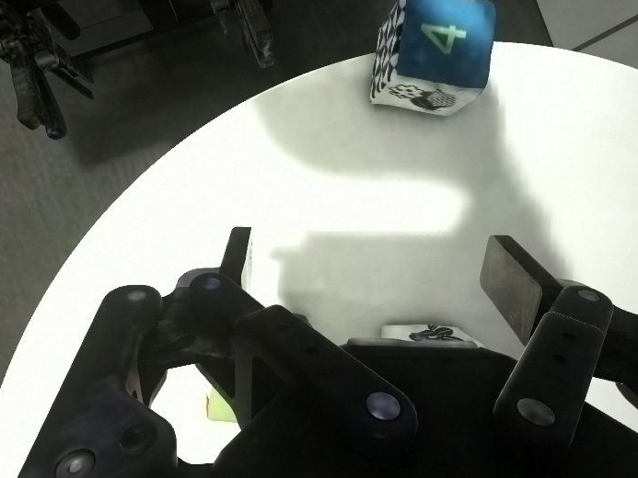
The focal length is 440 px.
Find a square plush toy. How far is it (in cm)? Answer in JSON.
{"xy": [429, 75], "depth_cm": 34.8}
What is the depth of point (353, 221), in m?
0.429
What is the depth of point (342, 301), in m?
0.428
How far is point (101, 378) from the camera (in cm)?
8.3
